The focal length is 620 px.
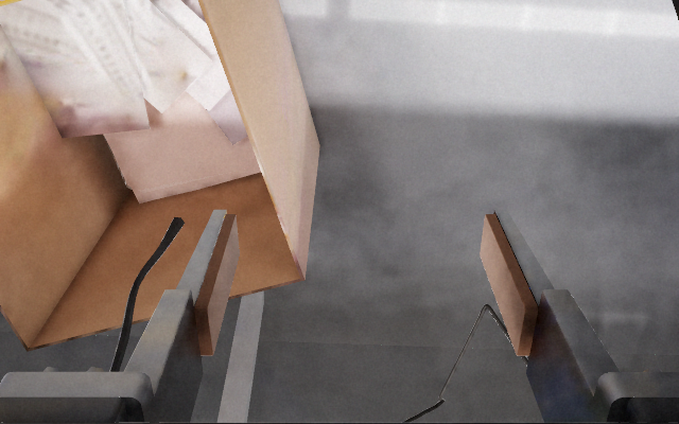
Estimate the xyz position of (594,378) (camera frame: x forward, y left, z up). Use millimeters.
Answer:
(116, -48, -32)

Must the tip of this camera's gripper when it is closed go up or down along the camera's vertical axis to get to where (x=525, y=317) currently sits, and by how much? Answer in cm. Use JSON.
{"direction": "down", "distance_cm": 1.8}

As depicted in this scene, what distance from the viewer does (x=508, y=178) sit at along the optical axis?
1.12m

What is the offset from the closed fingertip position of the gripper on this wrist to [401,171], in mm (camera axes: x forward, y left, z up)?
(919, -105, 80)

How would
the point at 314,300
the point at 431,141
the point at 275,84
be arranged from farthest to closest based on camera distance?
1. the point at 314,300
2. the point at 431,141
3. the point at 275,84

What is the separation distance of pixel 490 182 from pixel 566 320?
101.9cm

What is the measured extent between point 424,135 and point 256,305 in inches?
17.73

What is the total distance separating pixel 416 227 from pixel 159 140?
0.49m

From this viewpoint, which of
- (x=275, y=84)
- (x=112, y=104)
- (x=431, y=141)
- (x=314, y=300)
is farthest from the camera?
(x=314, y=300)

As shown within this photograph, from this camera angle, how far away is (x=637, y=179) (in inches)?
44.26

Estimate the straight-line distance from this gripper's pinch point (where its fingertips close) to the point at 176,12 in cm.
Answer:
77.5

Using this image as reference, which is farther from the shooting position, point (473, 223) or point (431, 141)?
point (473, 223)

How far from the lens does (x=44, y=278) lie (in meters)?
0.81

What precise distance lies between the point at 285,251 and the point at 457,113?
0.45 metres

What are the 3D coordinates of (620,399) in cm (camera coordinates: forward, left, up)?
(10.5, -4.8, -3.2)

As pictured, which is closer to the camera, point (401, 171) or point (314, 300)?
point (401, 171)

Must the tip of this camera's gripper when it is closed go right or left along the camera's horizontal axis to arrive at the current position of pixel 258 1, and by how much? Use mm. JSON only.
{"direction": "left", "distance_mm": 111}

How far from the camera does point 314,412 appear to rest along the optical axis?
1.40m

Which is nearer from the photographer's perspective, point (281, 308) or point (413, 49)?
point (413, 49)

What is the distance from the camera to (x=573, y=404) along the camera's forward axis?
123mm

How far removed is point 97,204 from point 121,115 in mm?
158

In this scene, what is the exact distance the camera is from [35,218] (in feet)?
2.66

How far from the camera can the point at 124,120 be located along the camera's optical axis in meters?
0.92

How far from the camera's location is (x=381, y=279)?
122.3 cm

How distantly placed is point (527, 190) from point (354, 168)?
12.67 inches

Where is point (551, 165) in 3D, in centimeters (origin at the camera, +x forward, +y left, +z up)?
(110.7, -38.0, 8.3)

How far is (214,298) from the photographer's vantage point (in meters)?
0.15
